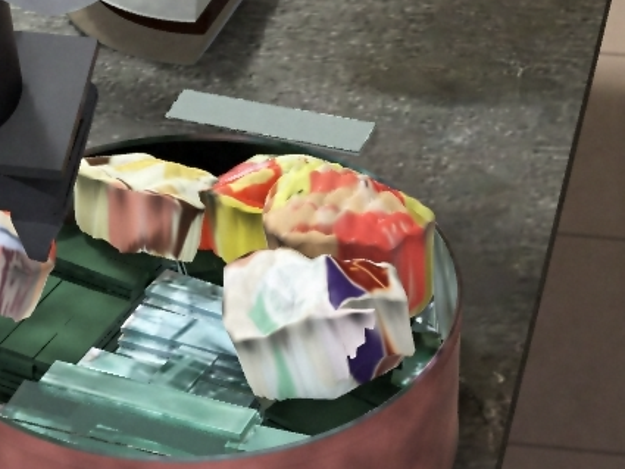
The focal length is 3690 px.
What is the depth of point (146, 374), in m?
1.49
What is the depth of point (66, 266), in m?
1.56
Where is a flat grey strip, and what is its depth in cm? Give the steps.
Location: (190, 103)
Opposite edges: (174, 101), (367, 139)
Size in pixels = sqrt((367 - 174)^2 + (139 - 101)^2) = 197 px
Real size: about 9.6 cm
Depth = focal length * real size / size in pixels = 3690 * 9.6 / 197 = 179.8 cm
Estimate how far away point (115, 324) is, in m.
1.53
